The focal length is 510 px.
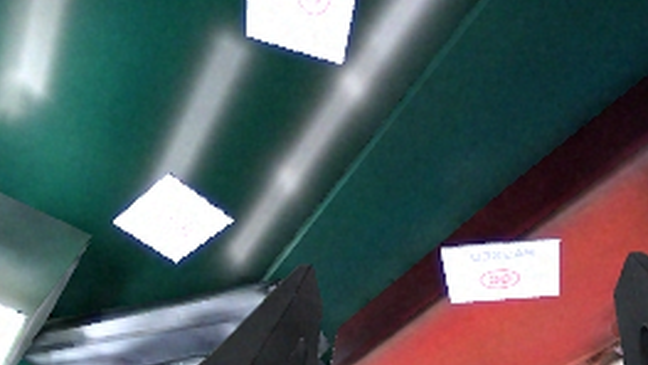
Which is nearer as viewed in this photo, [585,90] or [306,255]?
[585,90]

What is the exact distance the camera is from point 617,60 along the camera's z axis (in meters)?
0.164

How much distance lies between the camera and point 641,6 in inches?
6.01

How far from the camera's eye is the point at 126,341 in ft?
0.963

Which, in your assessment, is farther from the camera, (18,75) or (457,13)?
(18,75)

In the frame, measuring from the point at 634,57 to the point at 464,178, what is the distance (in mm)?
79

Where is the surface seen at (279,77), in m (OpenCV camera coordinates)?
(-0.014, -0.037, 0.199)

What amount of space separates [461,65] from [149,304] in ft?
0.704

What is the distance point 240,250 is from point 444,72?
136mm

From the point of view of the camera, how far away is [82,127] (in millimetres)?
232

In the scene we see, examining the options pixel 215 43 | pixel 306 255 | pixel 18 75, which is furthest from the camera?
pixel 306 255

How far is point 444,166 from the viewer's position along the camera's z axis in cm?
20.6

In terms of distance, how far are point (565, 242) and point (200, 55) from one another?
0.495 feet

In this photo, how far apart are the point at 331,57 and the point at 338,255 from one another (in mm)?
101

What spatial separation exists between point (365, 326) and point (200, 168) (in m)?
0.108

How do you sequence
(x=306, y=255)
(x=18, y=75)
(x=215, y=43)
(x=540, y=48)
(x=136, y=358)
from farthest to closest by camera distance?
1. (x=136, y=358)
2. (x=306, y=255)
3. (x=18, y=75)
4. (x=215, y=43)
5. (x=540, y=48)

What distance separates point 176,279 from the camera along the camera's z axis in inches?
11.21

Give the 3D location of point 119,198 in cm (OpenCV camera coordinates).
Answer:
(-8.7, 0.9, 25.4)

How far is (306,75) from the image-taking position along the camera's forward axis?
0.196 meters

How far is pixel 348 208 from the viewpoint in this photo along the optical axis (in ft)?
0.757

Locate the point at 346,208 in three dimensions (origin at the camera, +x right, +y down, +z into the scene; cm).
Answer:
(1.2, 1.2, 23.1)

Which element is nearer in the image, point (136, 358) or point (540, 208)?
point (540, 208)

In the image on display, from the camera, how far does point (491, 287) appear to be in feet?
0.655
